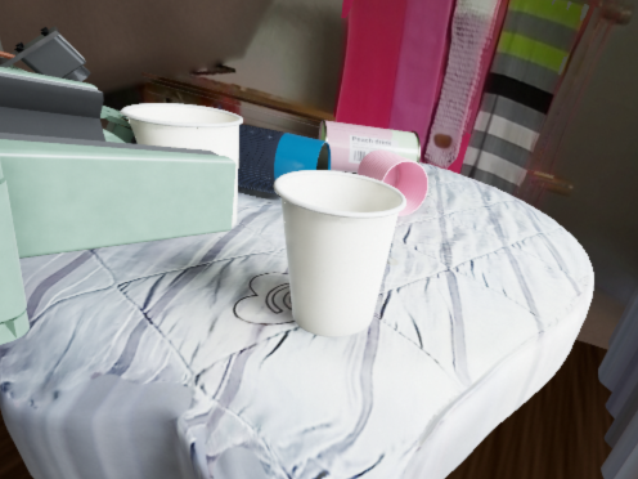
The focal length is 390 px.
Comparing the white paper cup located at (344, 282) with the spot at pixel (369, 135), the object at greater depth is the spot at pixel (369, 135).
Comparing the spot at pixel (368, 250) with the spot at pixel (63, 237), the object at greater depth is the spot at pixel (368, 250).
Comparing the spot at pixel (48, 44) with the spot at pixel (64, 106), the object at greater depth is the spot at pixel (48, 44).
